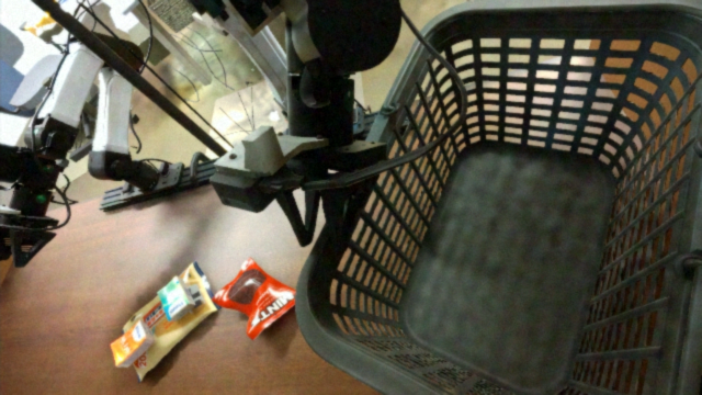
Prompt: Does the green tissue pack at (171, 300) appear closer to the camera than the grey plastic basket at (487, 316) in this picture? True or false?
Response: False.

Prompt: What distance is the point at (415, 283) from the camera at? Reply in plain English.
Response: The depth of the point at (415, 283) is 542 mm.

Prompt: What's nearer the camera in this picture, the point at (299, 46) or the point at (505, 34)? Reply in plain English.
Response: Of the two, the point at (299, 46) and the point at (505, 34), the one nearest the camera is the point at (299, 46).

